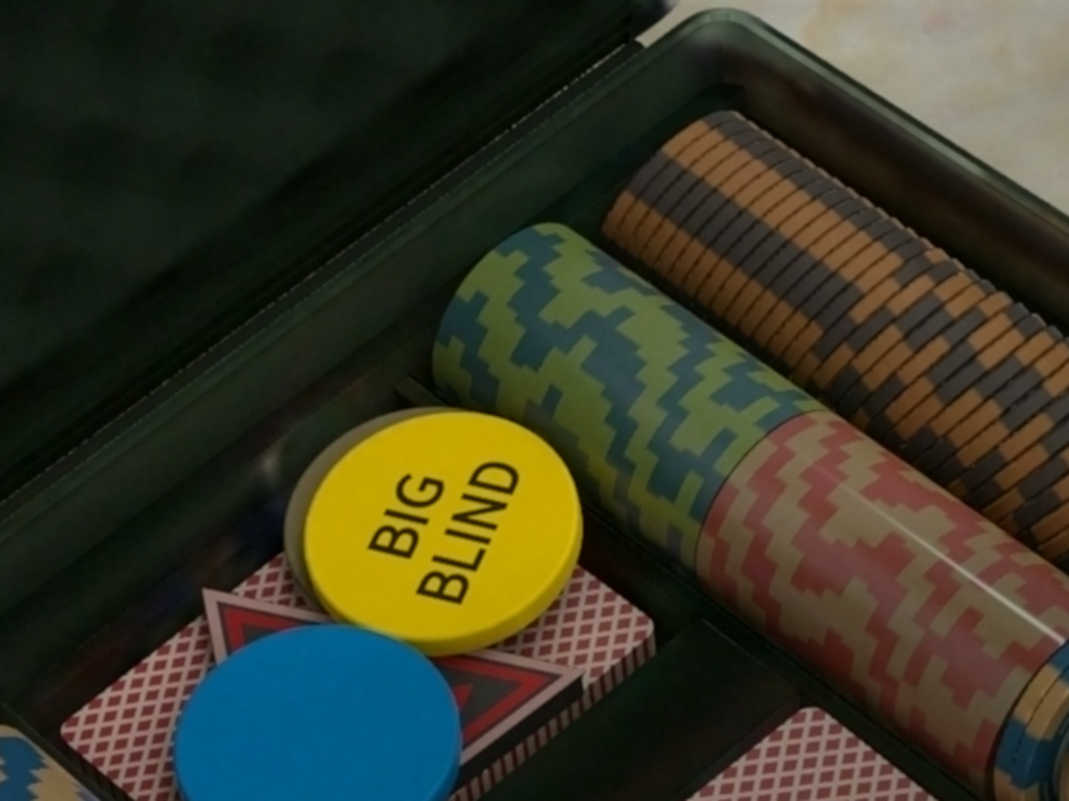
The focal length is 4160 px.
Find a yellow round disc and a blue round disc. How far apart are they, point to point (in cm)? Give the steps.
Yellow round disc: pixel (464, 493), depth: about 73.8 cm
Blue round disc: pixel (362, 720), depth: about 71.2 cm
Offset in the image plane: about 4.3 cm
Depth offset = 73.8 - 71.2 = 2.6 cm
Distance = sqrt(offset in the image plane^2 + depth offset^2) = sqrt(4.3^2 + 2.6^2) = 5.0 cm
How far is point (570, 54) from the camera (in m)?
0.79
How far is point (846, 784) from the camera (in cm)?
69.7
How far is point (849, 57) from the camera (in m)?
0.84
